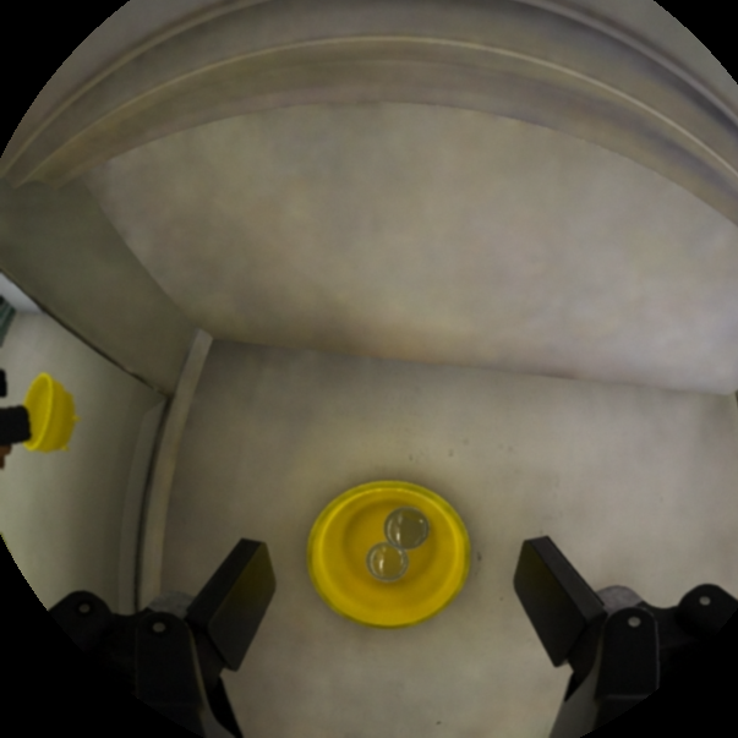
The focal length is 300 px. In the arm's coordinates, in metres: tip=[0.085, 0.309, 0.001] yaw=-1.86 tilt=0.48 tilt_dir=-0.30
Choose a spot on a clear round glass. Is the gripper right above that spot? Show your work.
Clear round glass: at (383, 566)
Spot straight below the gripper: (393, 539)
Offset right in the image ≈ -0.004 m
Offset up in the image ≈ -0.012 m
Image right, in the arm's axes = (cos(yaw), sin(yaw)) = (cos(-1.86), sin(-1.86)) = (-0.285, -0.958)
Image up, in the arm's axes = (-sin(yaw), cos(yaw)) = (0.958, -0.285)
Move = offset right × image right + offset up × image up = -0.004 × (-0.285, -0.958) + (-0.012) × (0.958, -0.285) = (-0.010, 0.007) m
Goal = tip + move = (0.085, 0.309) + (-0.010, 0.007) = (0.075, 0.316) m
Distance to move = √((-0.010)² + 0.007²) = 0.012 m
Lined up (within 0.02 m)? 0.012 < 0.02, so yes
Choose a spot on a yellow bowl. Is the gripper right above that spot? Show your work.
Yellow bowl: at (433, 579)
Spot straight below the gripper: (393, 539)
Offset right in the image ≈ 0.017 m
Offset up in the image ≈ -0.019 m
Image right, in the arm's axes = (cos(yaw), sin(yaw)) = (cos(-1.86), sin(-1.86)) = (-0.285, -0.958)
Image up, in the arm's axes = (-sin(yaw), cos(yaw)) = (0.958, -0.285)
Move = offset right × image right + offset up × image up = 0.017 × (-0.285, -0.958) + (-0.019) × (0.958, -0.285) = (-0.023, -0.011) m
Goal = tip + move = (0.085, 0.309) + (-0.023, -0.011) = (0.062, 0.298) m
Distance to move = √((-0.023)² + (-0.011)²) = 0.025 m
Lined up (within 0.02 m)? 0.025 ≥ 0.02, so no
